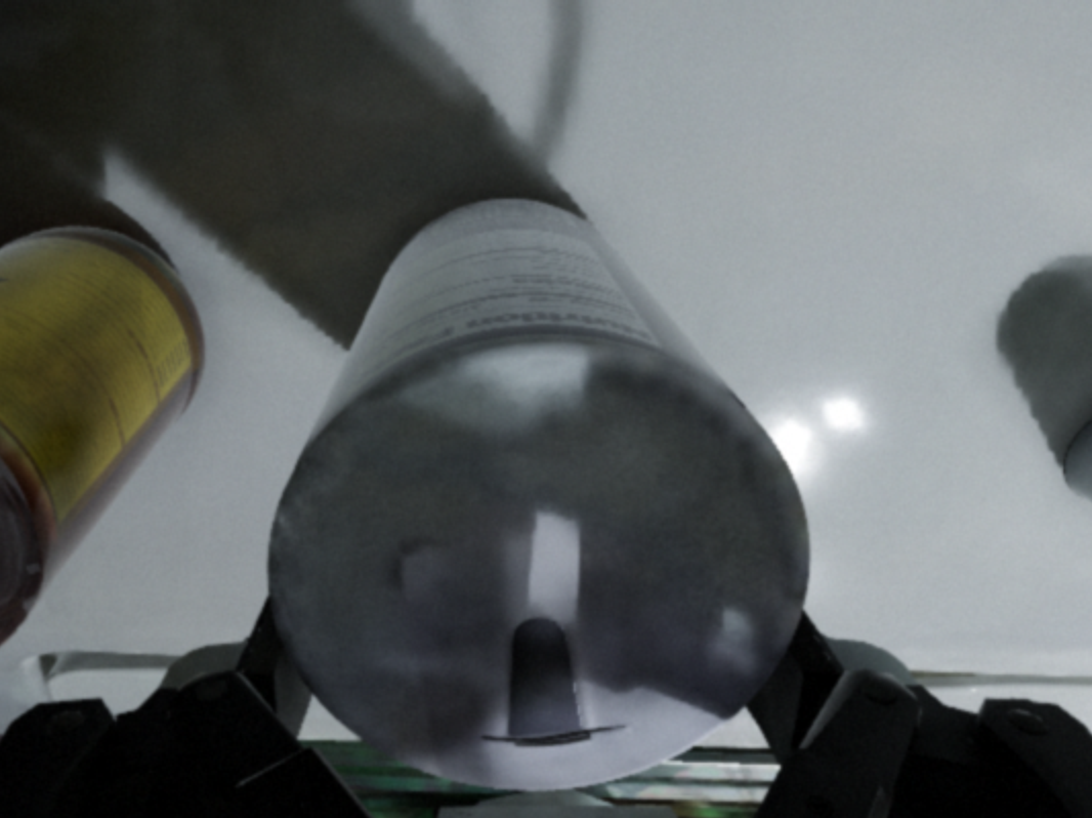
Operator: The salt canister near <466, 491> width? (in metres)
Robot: about 0.083 m
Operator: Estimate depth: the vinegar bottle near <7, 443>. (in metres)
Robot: about 0.146 m
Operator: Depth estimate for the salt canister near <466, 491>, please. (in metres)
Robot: about 0.116 m
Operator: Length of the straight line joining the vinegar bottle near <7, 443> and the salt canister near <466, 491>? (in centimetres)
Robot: about 9.1 cm
